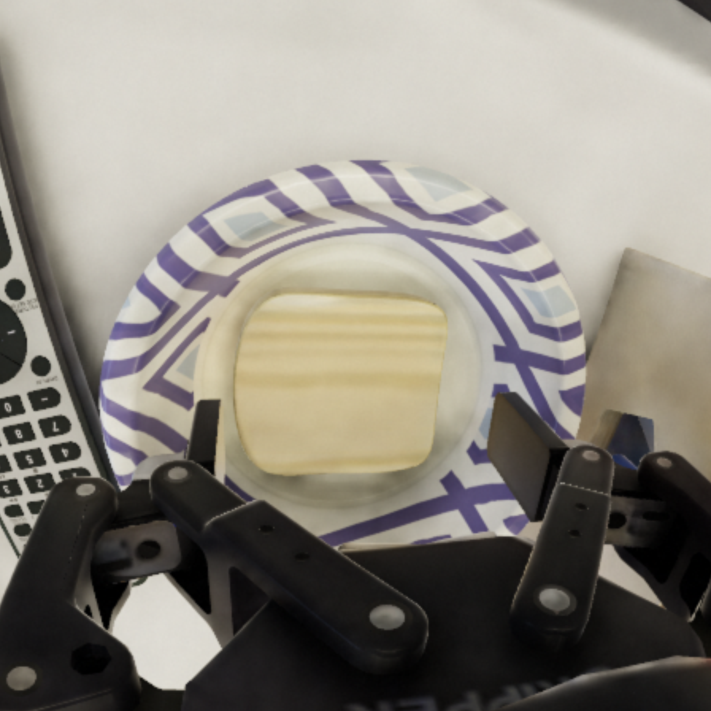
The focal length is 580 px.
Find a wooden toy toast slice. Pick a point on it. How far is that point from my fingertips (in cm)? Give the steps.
Where the fingertips would meet: at (356, 408), depth: about 17.3 cm
Wooden toy toast slice: at (313, 365), depth: about 18.5 cm
Ahead = object depth - fingertip depth = 18.5 - 17.3 = 1.2 cm
Right of the fingertips: about -1.2 cm
Down from the fingertips: about -1.3 cm
Straight-line distance = sqrt(ahead^2 + right^2 + down^2) = sqrt(1.2^2 + (-1.2)^2 + (-1.3)^2) = 2.1 cm
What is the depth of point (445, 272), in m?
0.180
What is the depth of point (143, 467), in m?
0.127
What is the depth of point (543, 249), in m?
0.149
